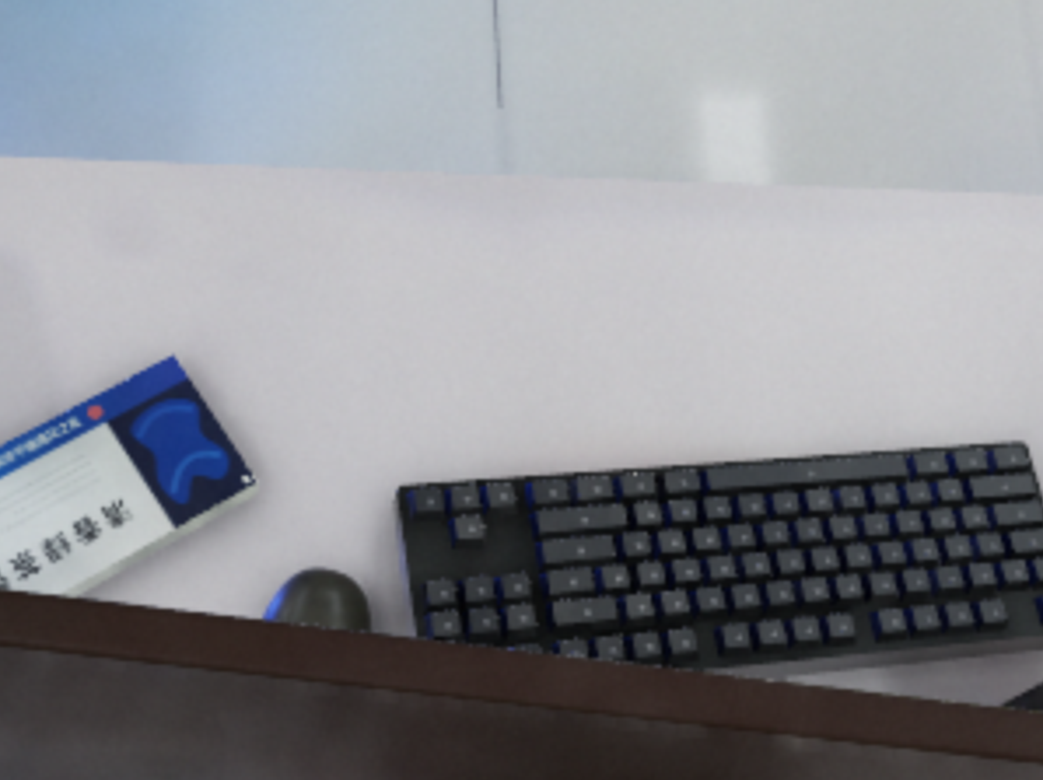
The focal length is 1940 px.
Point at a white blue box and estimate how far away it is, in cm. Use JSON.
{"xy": [47, 533], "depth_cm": 102.3}
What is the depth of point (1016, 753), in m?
0.50
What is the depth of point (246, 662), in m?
0.46
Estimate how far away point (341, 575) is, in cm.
104.4
